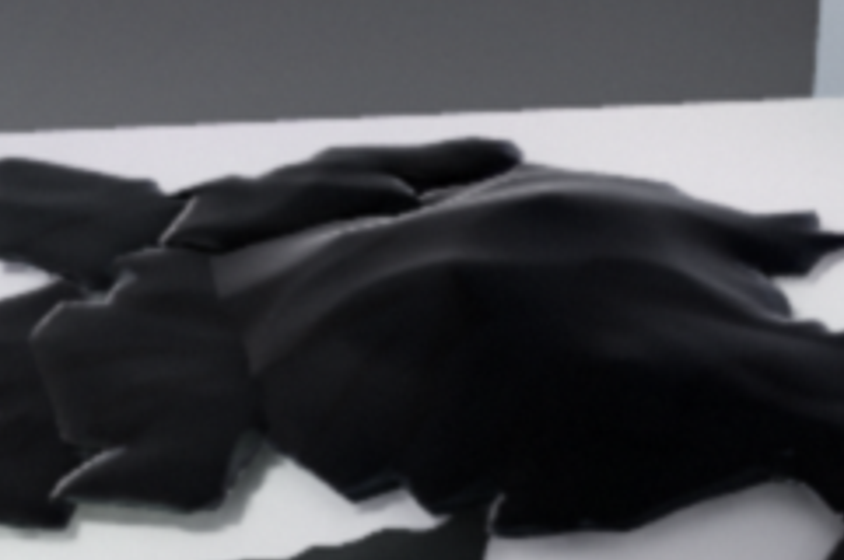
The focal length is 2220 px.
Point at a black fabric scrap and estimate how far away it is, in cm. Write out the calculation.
Pixel: (169, 369)
Endpoints: (49, 398), (248, 371)
Span in the image = sqrt((248 - 49)**2 + (398 - 371)**2) = 201 px
True span ~ 5.8 cm
Distance from the camera = focal length * true span / span in the image = 2220 * 5.8 / 201 = 64.1 cm
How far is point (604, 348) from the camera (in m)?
0.627
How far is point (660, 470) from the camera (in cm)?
60.4
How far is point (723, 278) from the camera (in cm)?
69.9
